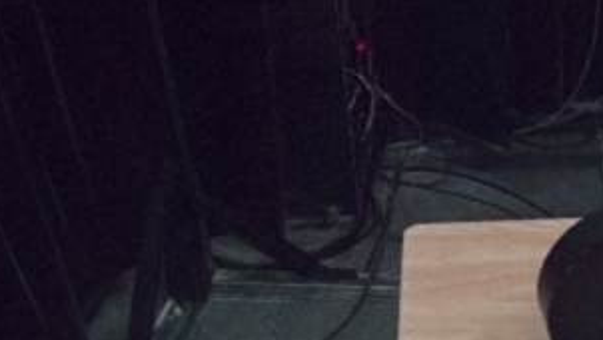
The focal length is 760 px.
What's the camera's distance to the point at (136, 139)?
6.1 feet
the depth at the point at (474, 33)?
6.8 feet
Depth of the point at (234, 27) from the viewer?
5.7 feet
